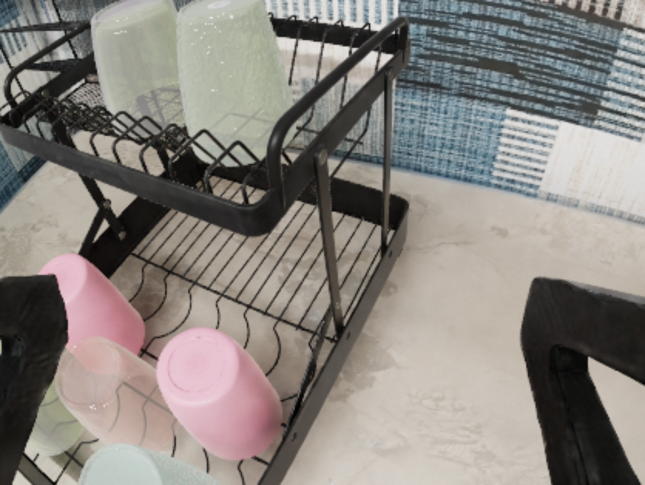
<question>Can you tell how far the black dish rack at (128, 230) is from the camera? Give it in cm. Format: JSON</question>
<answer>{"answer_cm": 46.9}</answer>
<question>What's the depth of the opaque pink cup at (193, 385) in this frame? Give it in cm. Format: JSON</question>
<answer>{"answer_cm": 26.1}</answer>
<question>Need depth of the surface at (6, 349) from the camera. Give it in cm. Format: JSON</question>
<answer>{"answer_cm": 6.9}</answer>
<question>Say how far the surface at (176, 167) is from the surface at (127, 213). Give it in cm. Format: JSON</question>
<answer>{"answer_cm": 8.7}</answer>
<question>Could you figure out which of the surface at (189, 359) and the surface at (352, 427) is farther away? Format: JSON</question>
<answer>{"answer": "surface at (352, 427)"}</answer>
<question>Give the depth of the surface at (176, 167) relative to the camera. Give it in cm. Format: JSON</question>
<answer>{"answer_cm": 50.9}</answer>
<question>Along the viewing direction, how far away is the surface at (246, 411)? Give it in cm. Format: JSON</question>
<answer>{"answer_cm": 27.8}</answer>
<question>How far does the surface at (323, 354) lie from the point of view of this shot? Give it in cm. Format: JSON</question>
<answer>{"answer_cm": 40.9}</answer>
